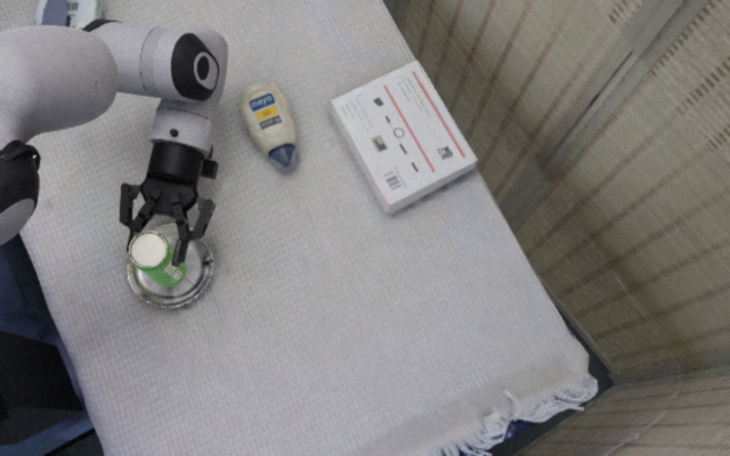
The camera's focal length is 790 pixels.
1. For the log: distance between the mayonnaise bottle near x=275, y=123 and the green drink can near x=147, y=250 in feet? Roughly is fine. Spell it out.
One foot.
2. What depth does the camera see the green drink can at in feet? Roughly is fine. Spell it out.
Four feet.
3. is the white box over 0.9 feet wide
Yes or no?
No.
